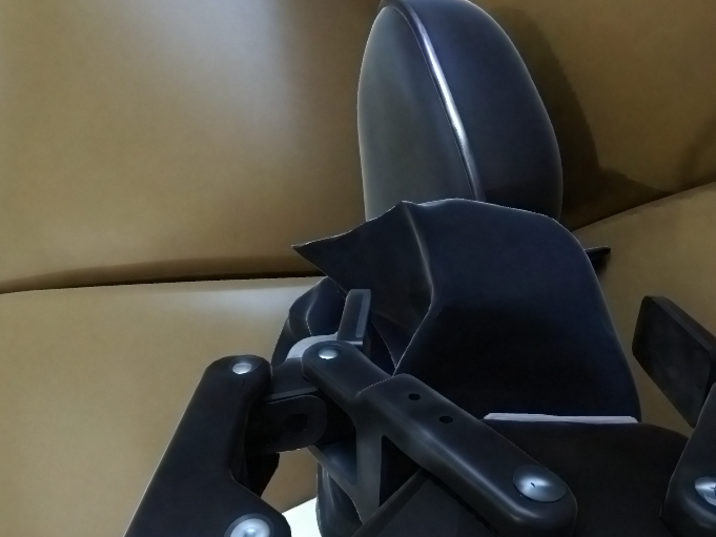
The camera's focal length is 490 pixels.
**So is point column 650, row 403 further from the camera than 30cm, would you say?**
no

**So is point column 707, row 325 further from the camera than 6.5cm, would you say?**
yes

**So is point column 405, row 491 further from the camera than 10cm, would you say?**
no

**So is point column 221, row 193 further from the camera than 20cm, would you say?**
yes

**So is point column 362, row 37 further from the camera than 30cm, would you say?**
yes

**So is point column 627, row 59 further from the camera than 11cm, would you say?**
yes

